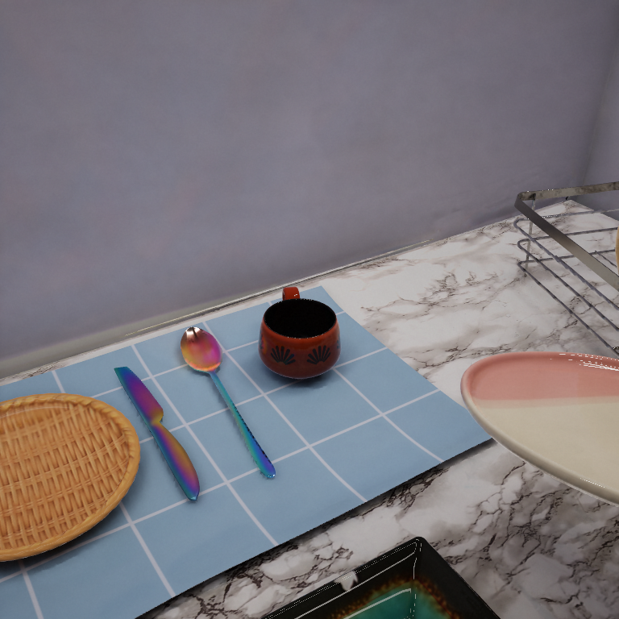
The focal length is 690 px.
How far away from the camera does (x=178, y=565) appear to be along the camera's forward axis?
0.507 m

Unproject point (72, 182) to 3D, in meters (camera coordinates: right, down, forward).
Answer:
(-0.229, -0.123, 0.671)

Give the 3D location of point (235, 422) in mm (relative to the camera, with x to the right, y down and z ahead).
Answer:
(-69, 105, 643)

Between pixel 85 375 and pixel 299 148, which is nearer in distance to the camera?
pixel 85 375

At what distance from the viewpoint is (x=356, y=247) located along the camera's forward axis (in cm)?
92.4

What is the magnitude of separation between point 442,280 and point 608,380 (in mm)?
402

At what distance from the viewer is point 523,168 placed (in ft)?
3.376

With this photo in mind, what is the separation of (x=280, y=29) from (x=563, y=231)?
20.39 inches

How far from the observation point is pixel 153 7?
637 mm

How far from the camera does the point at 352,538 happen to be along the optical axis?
537 mm

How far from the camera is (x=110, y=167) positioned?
685 mm

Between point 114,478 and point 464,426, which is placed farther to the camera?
point 464,426

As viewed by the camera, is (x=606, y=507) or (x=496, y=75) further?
(x=496, y=75)

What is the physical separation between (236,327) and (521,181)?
20.85 inches

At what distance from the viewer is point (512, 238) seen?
3.199 feet

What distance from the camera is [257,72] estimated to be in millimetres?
725

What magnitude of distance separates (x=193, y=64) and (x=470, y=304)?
1.353 feet

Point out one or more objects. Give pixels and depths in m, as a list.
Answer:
- metal dish rack (595,267): 0.693 m
